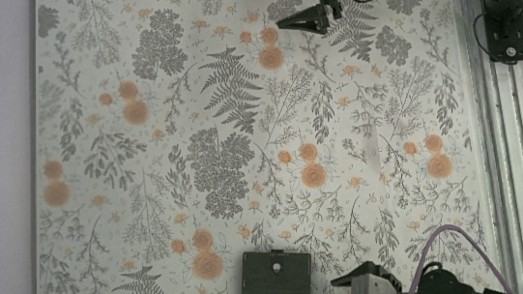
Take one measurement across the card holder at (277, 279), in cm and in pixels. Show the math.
Physical size ~ 10.6 cm
Opposite edges: (241, 275), (311, 276)
Apparent size = sqrt((311 - 241)**2 + (276 - 275)**2) = 70 px
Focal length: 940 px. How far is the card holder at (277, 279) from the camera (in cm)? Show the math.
Depth = focal length * physical size / apparent size = 940 * 10.6 / 70 = 142.3 cm
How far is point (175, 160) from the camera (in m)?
1.511
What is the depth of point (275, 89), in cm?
155.1
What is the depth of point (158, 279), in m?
1.455
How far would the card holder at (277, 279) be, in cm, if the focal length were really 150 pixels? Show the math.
Depth = focal length * physical size / apparent size = 150 * 10.6 / 70 = 22.7 cm
